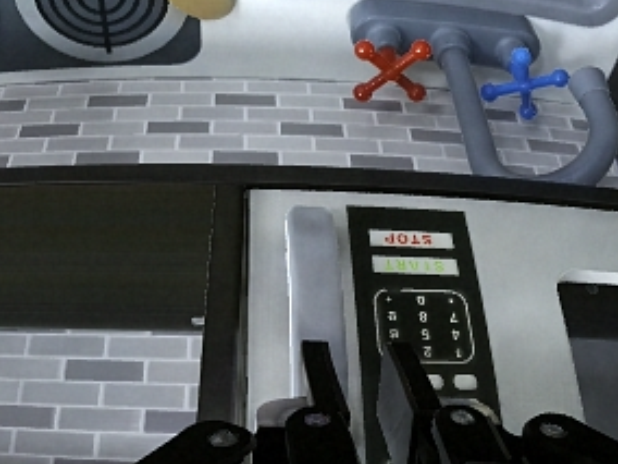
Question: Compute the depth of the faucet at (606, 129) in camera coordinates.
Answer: Somewhere near 0.329 m.

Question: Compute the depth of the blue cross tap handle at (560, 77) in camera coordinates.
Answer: Somewhere near 0.409 m.

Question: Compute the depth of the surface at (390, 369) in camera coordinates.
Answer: Somewhere near 0.158 m.

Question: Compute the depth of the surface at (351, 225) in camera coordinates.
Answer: Somewhere near 0.257 m.

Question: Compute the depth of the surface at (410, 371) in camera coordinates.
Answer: Somewhere near 0.151 m.

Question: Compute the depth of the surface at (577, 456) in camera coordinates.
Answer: Somewhere near 0.112 m.

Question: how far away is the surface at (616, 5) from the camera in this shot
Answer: Estimated at 0.430 m.

